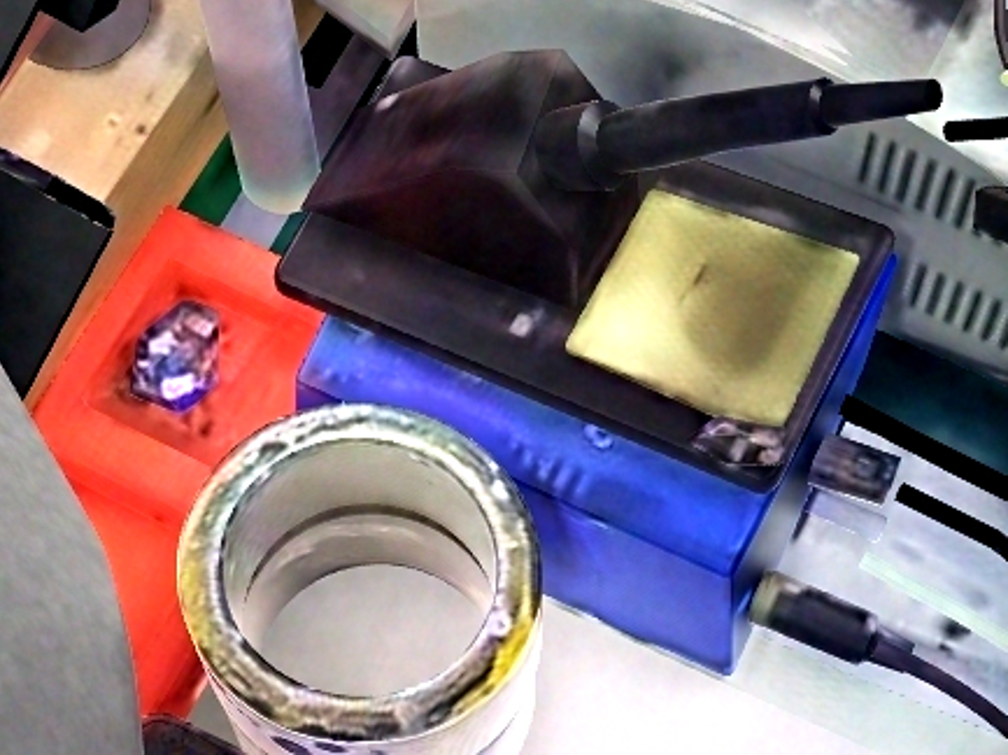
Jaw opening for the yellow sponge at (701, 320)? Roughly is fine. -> approximately 6cm
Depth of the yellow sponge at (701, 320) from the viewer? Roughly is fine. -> approximately 70cm
